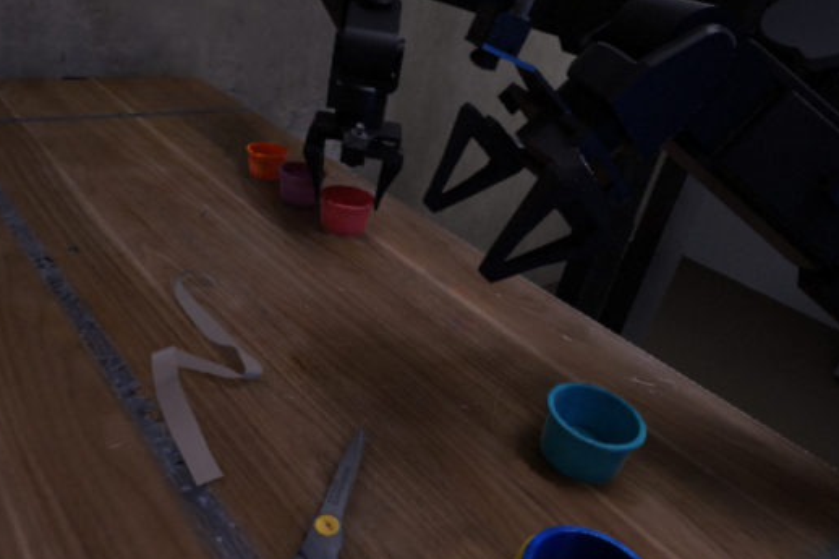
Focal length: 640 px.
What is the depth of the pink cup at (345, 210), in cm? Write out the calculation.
Actual span ~ 6.0 cm
Endpoints: (320, 202), (367, 218)
Apparent span = sqrt((367 - 320)**2 + (218 - 202)**2) = 50 px
Distance from the camera = focal length * actual span / apparent span = 640 * 6.0 / 50 = 76.8 cm
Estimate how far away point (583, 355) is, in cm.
63.1
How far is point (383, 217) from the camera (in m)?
0.848
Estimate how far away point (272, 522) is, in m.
0.404
